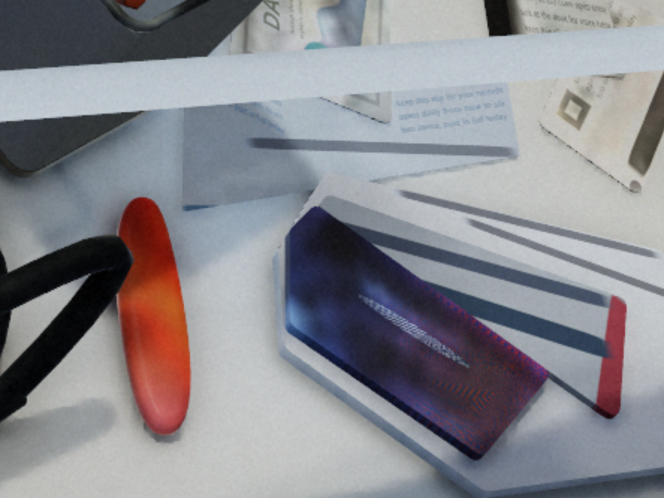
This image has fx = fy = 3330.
(1) distance camera the dark purple rectangle located at (428, 364)
Report lengths in metres. Leave out the unit.
Solution: 1.032
(2) 2.2 m: is the card located at (524, 314) farther than that from the camera?
Solution: No
(3) In three-dimensional space, how far apart are the card located at (524, 314) and the spot at (564, 263), in metres? Leave out the unit.
Solution: 0.031
(4) The spot at (163, 271) — depth, in metres? Leave out the unit.
Solution: 1.012
(5) Of the spot at (661, 6) and the spot at (250, 474), which has the smaller depth?
Solution: spot at (250, 474)
(6) Estimate the distance between the camera and the spot at (479, 464). Report lengths in metres. Leave out the unit.
Solution: 1.025
(7) What is the distance between the dark purple rectangle located at (428, 364) and the spot at (102, 286), measured point to point, in metres? Leave out the unit.
Solution: 0.134
